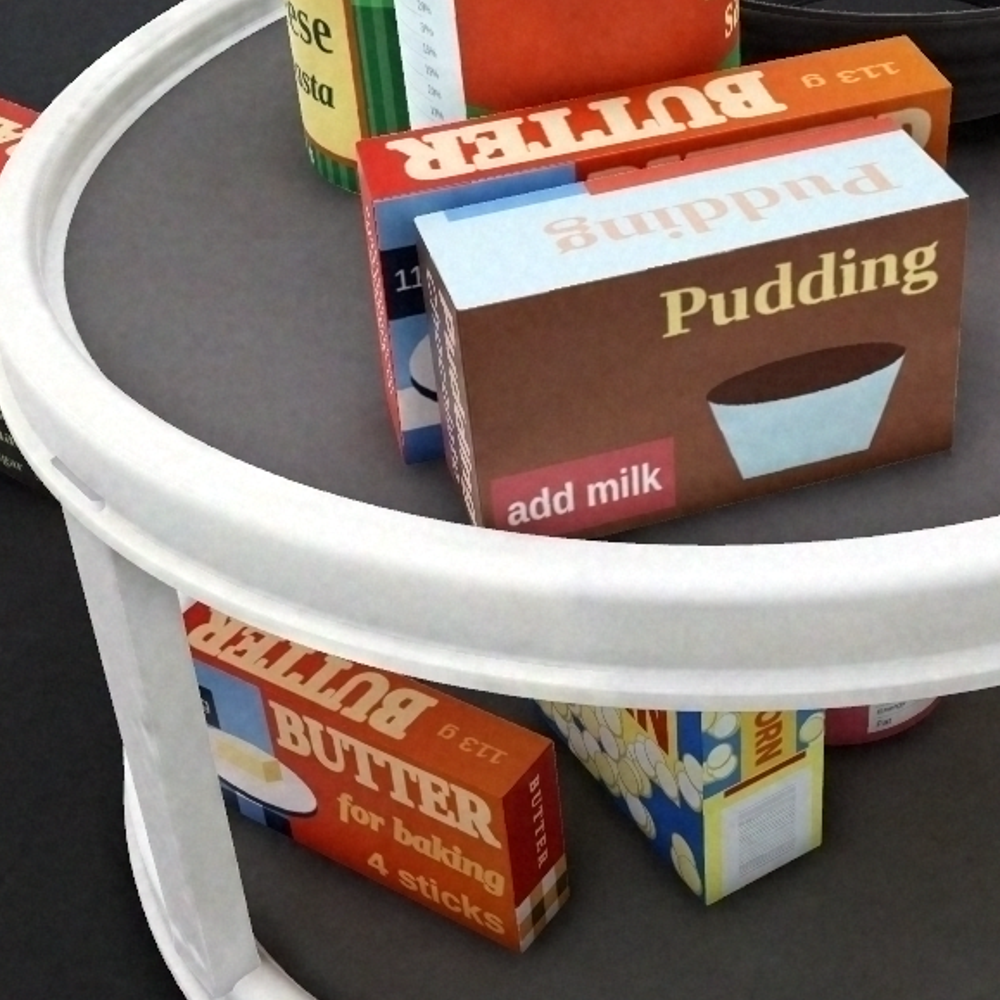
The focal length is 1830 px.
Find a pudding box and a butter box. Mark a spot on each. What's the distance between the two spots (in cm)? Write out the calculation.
Pudding box: at (651, 391), depth ≈ 28.7 cm
Butter box: at (826, 97), depth ≈ 30.7 cm
Offset in the image plane ≈ 5.8 cm
Depth offset = 30.7 − 28.7 = 2.0 cm
Total distance = √(offset in the image plane² + depth offset²) = √(5.8² + 2.0²) = 6.1 cm
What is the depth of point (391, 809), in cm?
41.7
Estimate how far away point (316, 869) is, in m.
0.444
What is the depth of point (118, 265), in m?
0.384
